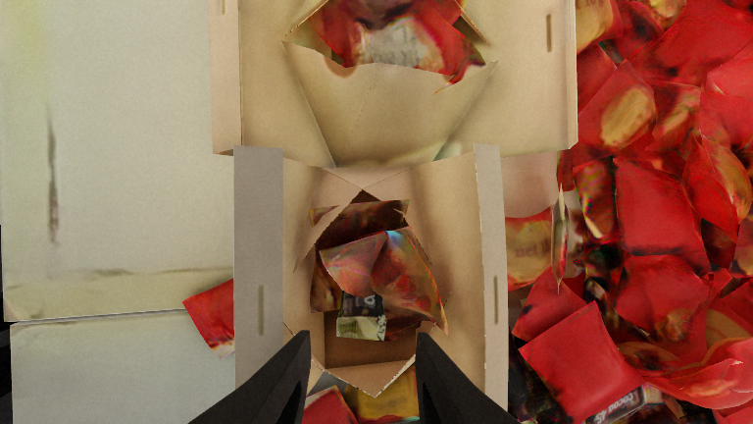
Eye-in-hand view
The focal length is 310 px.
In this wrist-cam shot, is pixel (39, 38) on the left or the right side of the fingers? Easy: left.
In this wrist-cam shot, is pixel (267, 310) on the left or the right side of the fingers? Easy: left.
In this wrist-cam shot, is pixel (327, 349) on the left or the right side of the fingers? Easy: left.
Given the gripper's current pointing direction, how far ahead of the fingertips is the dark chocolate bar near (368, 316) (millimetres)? Close to 55 millimetres.
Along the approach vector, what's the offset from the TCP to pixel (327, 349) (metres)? Approximately 0.072 metres.
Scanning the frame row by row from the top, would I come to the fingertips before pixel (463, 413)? Yes.
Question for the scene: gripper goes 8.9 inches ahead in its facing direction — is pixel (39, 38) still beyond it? No
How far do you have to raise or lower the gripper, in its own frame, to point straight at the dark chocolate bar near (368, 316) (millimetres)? It's 33 millimetres down in the gripper's frame.
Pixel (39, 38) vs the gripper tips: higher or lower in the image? Pixel (39, 38) is higher in the image.
